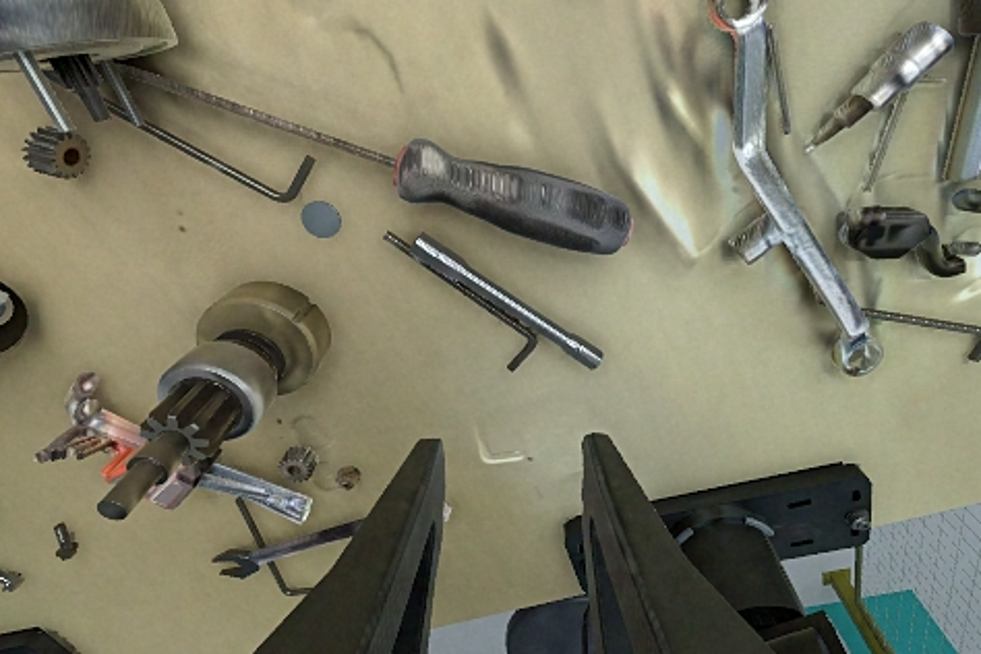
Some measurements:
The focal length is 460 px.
Gripper-to-silver combination wrench seen at (265, 555) alignment offset, please.
17.6 centimeters to the left, then 25.1 centimeters down
Gripper-to-point (659, 30) alignment offset, please.
6.3 centimeters to the right, then 7.2 centimeters up
how far is the silver ring wrench seen at (849, 319) off the gripper centerline, left or right?
16.7 centimeters to the right
Still short of the silver combination wrench seen at (265, 555) after the jaws advance 6 centimeters straight ahead? Yes or no?
yes
Moving forward 6.8 centimeters along where it's aimed, does the hand stay short of the silver ring wrench seen at (849, 319)? Yes or no?
yes
what is distance of point (659, 30) to the camera
approximately 19.5 centimeters
